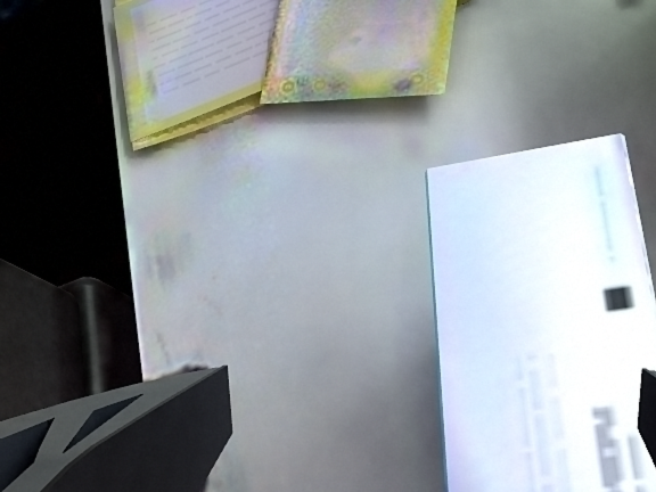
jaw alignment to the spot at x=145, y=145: 11.9 cm left / 1.4 cm up.
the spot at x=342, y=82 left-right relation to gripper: Left.
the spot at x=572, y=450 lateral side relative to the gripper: Right.
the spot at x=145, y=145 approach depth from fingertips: 20.8 cm.
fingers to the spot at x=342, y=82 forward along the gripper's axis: 19.7 cm.
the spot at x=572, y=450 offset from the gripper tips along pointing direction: 2.4 cm.
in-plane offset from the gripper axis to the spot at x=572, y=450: 2.6 cm right / 1.7 cm down.
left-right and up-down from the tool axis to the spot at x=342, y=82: 3.6 cm left / 4.0 cm up.
